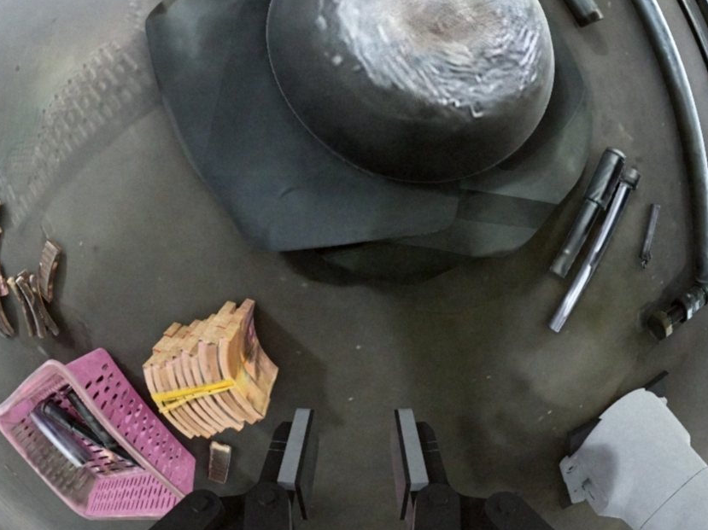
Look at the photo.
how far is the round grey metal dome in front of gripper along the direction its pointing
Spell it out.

Eight centimetres

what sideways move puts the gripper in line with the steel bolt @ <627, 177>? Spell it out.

Right by twenty-three centimetres

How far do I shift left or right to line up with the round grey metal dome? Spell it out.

Right by three centimetres

